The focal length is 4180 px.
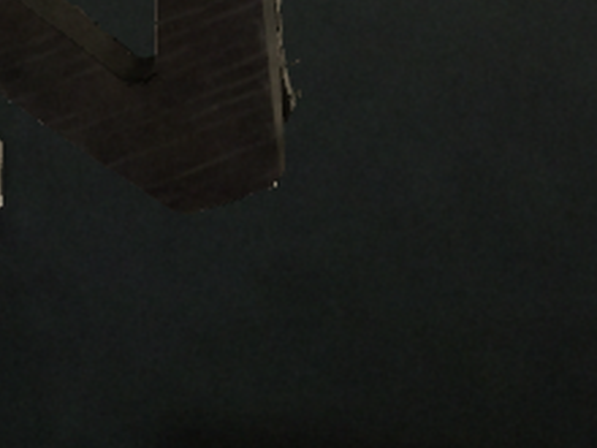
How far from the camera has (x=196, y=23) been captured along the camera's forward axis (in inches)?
14.98

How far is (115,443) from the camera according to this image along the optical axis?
79.9 cm

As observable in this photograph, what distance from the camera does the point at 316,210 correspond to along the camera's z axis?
2.495ft

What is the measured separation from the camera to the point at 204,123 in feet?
1.269

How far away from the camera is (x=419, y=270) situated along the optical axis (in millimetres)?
763

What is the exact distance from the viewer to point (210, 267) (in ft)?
2.534

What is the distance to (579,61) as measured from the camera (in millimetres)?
732

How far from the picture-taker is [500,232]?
755 millimetres

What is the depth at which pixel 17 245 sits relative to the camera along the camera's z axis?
2.555ft
